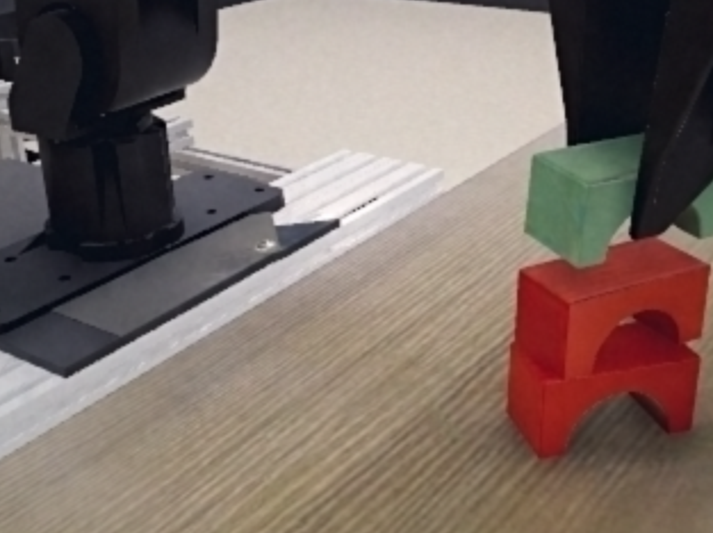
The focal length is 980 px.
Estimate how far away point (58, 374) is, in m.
0.399
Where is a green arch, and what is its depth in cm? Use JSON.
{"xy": [584, 185], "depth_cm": 29.2}
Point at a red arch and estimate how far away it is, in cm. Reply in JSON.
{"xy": [563, 338], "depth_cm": 31.4}
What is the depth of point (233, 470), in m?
0.329
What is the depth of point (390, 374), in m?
0.383
